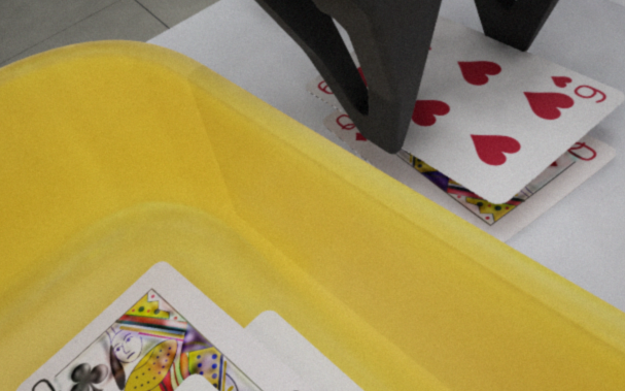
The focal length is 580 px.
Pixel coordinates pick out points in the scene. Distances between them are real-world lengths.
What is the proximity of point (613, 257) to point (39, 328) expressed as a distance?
16.6cm

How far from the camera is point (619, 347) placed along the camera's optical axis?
2.95 inches

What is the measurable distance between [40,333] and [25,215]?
0.119 ft

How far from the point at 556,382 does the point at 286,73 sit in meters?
0.178

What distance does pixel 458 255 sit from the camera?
91 millimetres

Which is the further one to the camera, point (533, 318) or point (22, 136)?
point (22, 136)

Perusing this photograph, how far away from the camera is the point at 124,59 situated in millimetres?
153

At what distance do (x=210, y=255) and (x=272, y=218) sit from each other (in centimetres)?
4.4

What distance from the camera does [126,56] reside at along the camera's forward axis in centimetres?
15.2

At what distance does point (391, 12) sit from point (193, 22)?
20.3 cm

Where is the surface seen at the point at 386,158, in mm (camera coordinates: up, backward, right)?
(12, -195, 25)

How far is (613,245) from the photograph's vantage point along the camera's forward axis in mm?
157

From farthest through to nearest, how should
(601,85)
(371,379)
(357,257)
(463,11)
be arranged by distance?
1. (463,11)
2. (601,85)
3. (371,379)
4. (357,257)

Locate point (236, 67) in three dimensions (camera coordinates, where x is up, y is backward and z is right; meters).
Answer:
(0.055, -0.253, -0.033)

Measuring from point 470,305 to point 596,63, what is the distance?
0.479 ft

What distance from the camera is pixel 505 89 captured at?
17.5cm

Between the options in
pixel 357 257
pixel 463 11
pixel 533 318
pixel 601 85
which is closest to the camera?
pixel 533 318

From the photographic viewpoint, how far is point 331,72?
15.8 centimetres

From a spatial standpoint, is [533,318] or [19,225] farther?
[19,225]

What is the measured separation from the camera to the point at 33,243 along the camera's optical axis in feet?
0.603

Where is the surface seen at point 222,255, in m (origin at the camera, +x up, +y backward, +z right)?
(-0.018, -0.181, -0.028)

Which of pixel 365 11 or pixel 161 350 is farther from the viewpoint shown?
pixel 161 350

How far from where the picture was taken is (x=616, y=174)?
172mm
